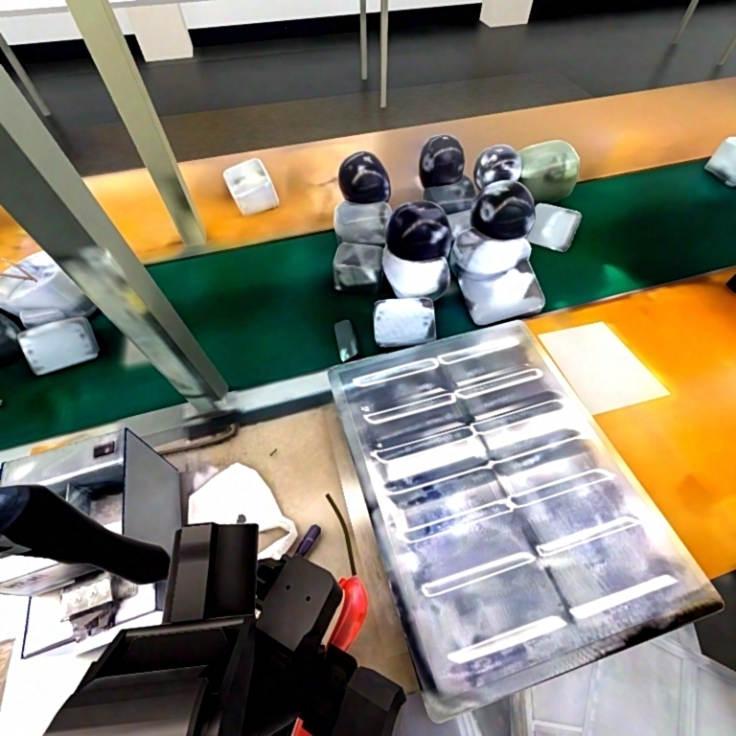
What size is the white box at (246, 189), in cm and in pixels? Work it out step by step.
Actual span: about 9.4 cm
Edge pixels: (232, 196), (270, 179)
Span in the image = sqrt((270 - 232)^2 + (196 - 179)^2) = 42 px
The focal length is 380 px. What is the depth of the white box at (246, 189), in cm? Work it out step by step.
Distance from the camera = focal length * actual span / span in the image = 380 * 9.4 / 42 = 85.0 cm
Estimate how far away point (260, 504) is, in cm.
51.5
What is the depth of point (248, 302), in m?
0.766
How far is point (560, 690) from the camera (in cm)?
65.1
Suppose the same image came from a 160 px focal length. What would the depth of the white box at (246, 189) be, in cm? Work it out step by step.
Distance from the camera = focal length * actual span / span in the image = 160 * 9.4 / 42 = 35.8 cm
